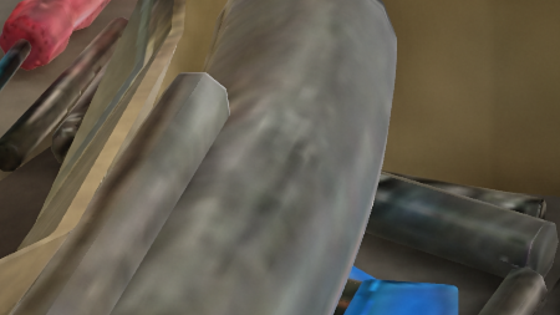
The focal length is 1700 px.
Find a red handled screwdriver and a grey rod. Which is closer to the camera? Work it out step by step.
Red handled screwdriver: at (34, 45), depth ≈ 55.5 cm
Grey rod: at (87, 282), depth ≈ 27.4 cm
Comparison: 27.4 < 55.5
Closer to the camera: grey rod
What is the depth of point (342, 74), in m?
0.368
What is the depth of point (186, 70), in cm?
45.2
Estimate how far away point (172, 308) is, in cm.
28.8
